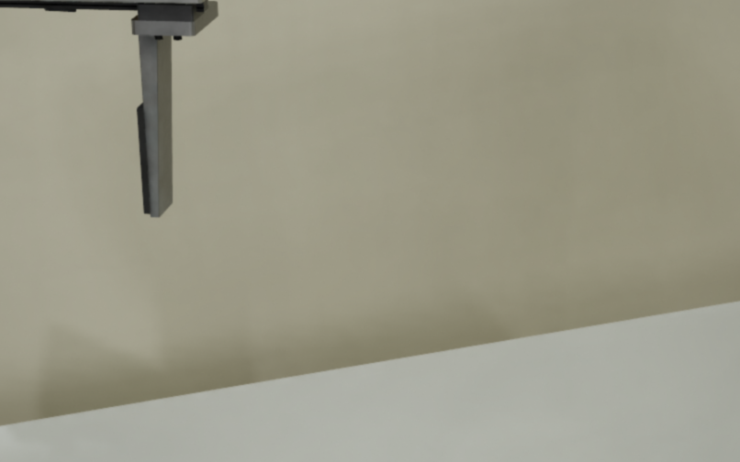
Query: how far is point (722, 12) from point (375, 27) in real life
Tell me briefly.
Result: 0.30 m
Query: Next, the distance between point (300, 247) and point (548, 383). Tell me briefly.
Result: I'd say 0.21 m.
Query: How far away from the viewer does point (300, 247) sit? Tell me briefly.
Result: The camera is 1.31 m from point (300, 247).
